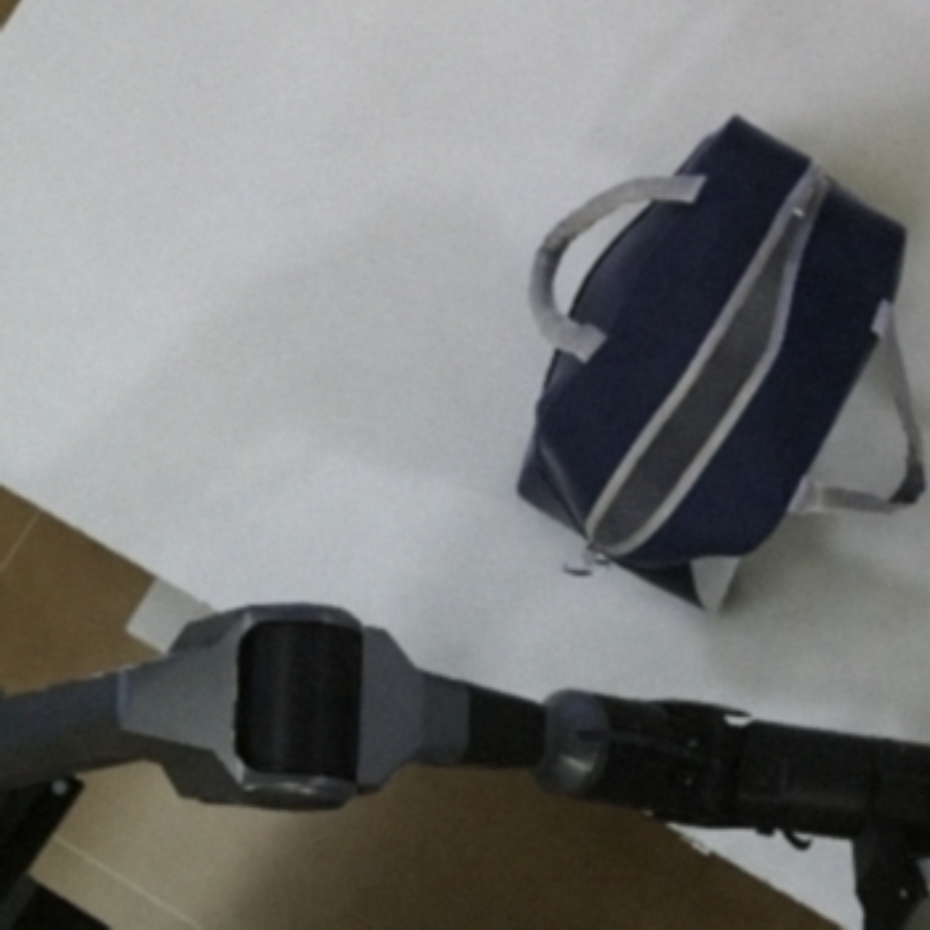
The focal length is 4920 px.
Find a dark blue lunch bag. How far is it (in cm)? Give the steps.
Pixel: (755, 382)
Endpoints: (616, 183), (793, 514)
Size in pixels = sqrt((793 - 616)**2 + (514 - 183)**2) = 375 px
Physical size ~ 21.0 cm
Distance = focal length * physical size / size in pixels = 4920 * 21.0 / 375 = 275.5 cm
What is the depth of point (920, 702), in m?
2.776
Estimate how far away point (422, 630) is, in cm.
278.7
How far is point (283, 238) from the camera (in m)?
2.831
